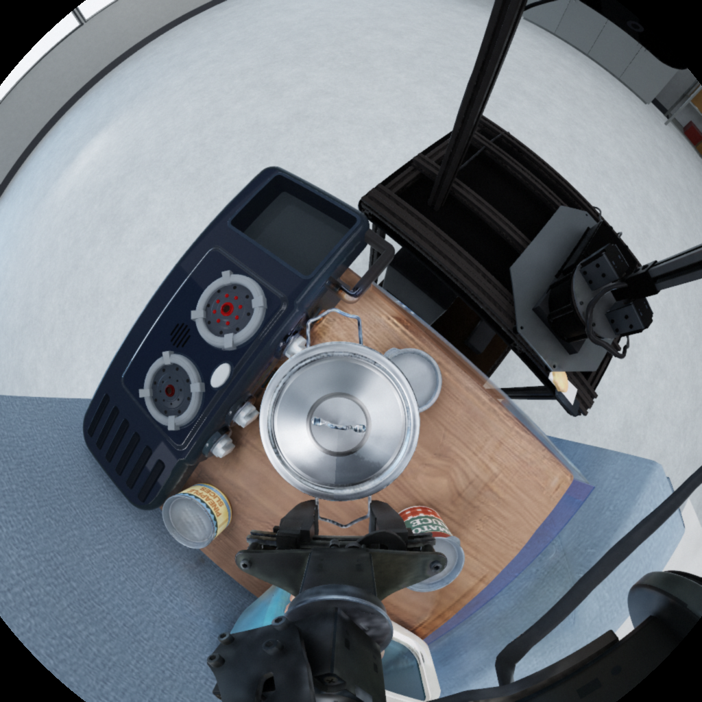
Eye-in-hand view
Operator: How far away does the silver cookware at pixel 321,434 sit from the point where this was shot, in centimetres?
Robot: 17.9 centimetres
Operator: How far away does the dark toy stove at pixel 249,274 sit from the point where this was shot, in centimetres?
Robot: 30.5 centimetres
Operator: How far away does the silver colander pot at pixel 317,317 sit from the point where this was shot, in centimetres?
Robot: 19.3 centimetres
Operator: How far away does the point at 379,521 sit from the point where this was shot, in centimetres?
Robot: 14.5 centimetres
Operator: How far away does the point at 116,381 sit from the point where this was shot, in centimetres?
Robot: 29.5 centimetres
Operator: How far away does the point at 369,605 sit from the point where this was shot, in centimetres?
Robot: 7.3 centimetres
